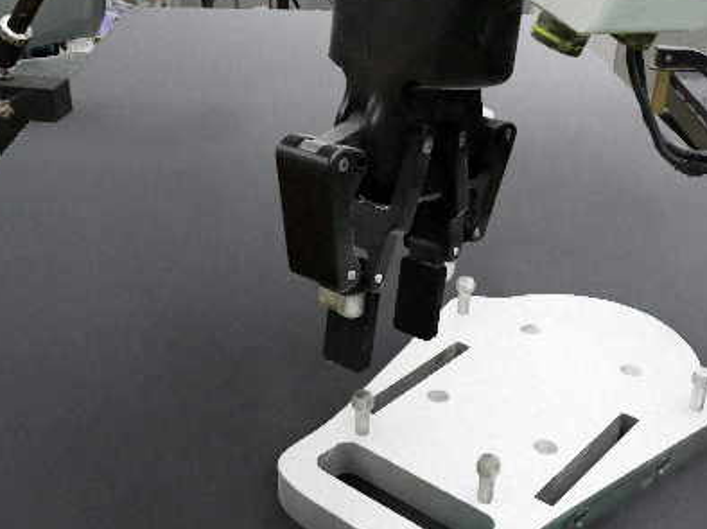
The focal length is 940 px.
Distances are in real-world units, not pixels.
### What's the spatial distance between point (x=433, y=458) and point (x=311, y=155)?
200 millimetres

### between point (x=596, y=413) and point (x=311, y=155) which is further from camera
point (x=596, y=413)

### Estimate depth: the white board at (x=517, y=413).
510 millimetres

